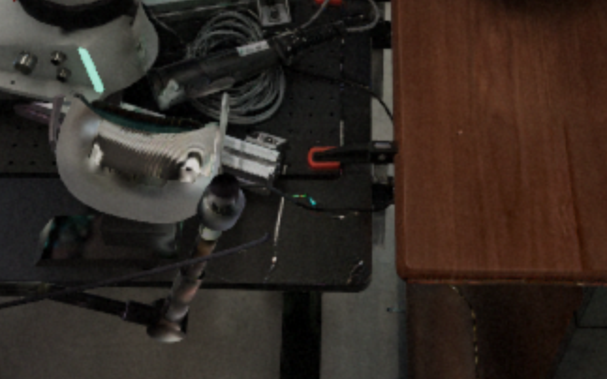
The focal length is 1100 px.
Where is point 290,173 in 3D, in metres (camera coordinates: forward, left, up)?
(1.316, 0.015, 0.019)

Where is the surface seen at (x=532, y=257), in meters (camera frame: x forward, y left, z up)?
(1.213, -0.256, -0.077)

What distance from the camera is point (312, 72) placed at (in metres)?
1.40

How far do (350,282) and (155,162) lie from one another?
10.49 inches

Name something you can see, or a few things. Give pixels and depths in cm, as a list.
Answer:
- white rounded shell (93, 160): 115.2 cm
- black cable connector housing (200, 74): 133.1 cm
- grey cable (256, 96): 137.0 cm

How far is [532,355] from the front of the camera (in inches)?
75.08

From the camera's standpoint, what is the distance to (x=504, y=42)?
1381 millimetres

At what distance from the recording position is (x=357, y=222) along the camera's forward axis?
1294mm

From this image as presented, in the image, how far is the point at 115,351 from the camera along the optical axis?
6.557ft

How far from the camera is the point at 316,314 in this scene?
1.97m

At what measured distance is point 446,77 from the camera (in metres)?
1.35

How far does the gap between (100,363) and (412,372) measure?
55.1 cm

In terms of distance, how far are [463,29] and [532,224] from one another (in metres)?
0.30

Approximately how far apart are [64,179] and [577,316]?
0.66m

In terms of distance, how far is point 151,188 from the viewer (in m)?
1.15
